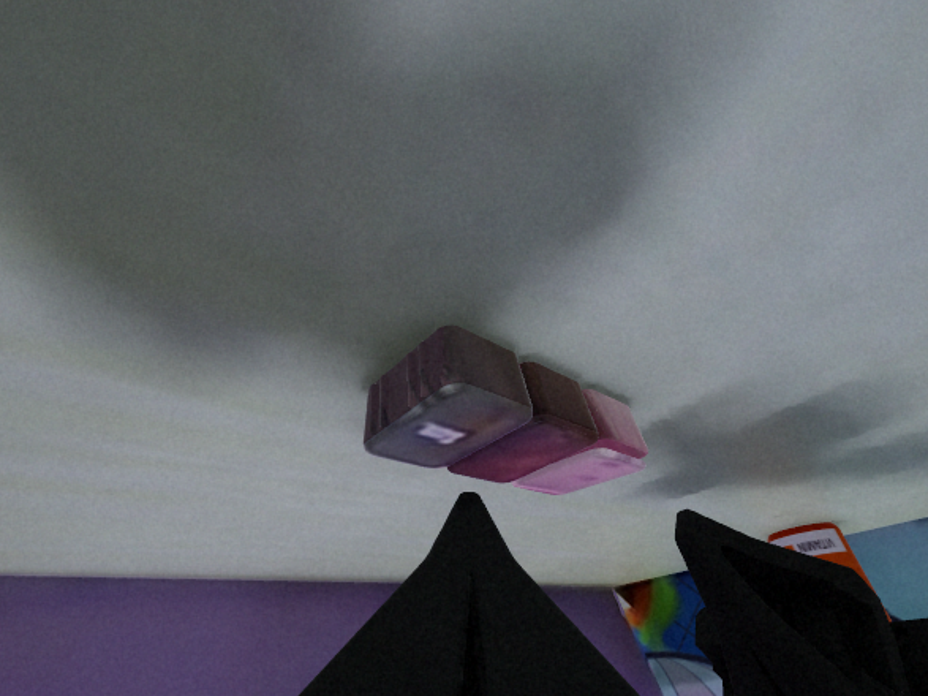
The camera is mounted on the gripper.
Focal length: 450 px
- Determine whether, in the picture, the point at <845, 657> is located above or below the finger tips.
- In the picture, the point at <845, 657> is below the finger tips.
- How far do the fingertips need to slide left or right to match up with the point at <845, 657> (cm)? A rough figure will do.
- 13 centimetres right.
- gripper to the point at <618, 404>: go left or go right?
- Right, no doubt.
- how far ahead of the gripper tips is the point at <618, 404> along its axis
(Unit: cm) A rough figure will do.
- About 4 centimetres.
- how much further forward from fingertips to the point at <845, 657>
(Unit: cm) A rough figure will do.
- 1 centimetre from the fingertips.
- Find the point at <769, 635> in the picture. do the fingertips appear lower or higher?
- The fingertips are higher in the picture.
